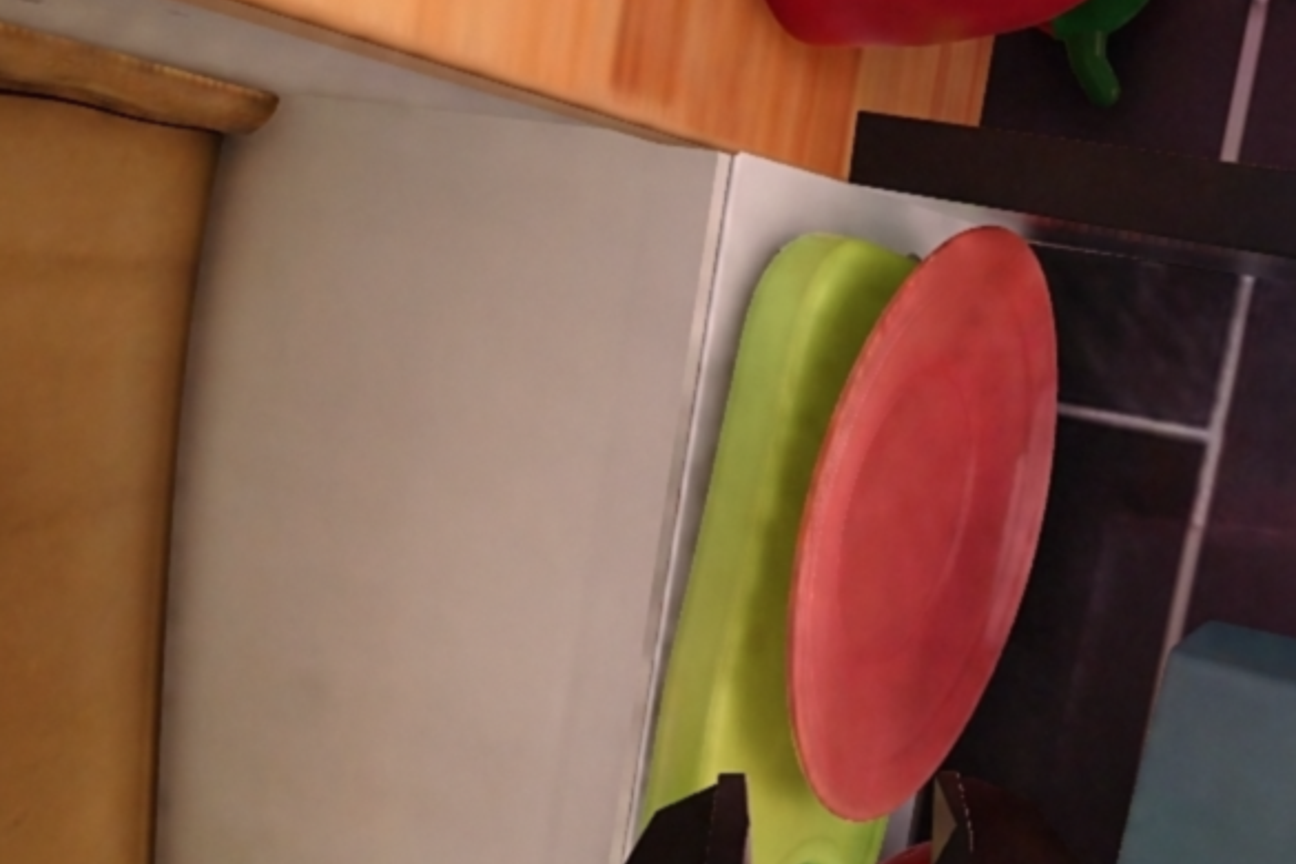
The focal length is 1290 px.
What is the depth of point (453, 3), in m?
0.13
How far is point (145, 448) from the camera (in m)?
0.22
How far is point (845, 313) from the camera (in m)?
0.19
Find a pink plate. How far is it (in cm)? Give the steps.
Position in the image: (927, 504)
Edges: (847, 819), (995, 226)
Size in pixels = sqrt((995 - 847)**2 + (819 - 226)**2) = 611 px
Physical size ~ 9.5 cm
Distance = focal length * physical size / size in pixels = 1290 * 9.5 / 611 = 20.1 cm
